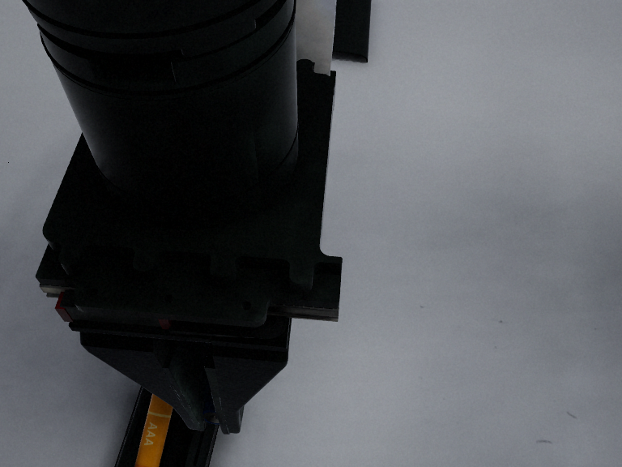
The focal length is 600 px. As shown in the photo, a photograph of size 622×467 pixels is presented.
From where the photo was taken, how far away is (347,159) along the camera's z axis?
36.5cm

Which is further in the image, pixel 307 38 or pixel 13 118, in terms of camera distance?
pixel 13 118

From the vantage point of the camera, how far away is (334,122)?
14.93 inches

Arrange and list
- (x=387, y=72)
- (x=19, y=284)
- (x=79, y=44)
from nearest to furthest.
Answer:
(x=79, y=44)
(x=19, y=284)
(x=387, y=72)

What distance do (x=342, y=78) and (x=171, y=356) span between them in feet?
0.878

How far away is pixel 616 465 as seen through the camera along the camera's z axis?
0.285 metres

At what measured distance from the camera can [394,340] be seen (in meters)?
0.308

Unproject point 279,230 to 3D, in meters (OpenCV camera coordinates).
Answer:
(-0.008, -0.001, 0.156)

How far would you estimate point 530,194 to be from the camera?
362 mm

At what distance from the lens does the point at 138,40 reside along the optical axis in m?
0.108

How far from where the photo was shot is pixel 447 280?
328 millimetres

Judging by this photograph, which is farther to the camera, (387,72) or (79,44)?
(387,72)

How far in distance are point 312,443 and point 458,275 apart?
0.121m

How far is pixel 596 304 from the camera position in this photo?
1.075ft

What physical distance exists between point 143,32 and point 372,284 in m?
0.234

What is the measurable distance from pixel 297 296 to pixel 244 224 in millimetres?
24

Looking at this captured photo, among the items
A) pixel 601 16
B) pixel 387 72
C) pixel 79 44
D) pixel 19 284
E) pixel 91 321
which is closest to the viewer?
pixel 79 44

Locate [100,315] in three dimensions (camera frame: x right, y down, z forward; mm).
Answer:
(-56, 22, 158)

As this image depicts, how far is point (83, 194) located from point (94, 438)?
0.508 feet

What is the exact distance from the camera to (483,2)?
0.449 metres

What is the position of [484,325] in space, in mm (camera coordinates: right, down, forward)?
(90, 48, 316)

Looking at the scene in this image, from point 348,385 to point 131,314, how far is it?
0.545ft

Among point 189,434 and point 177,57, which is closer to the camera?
point 177,57
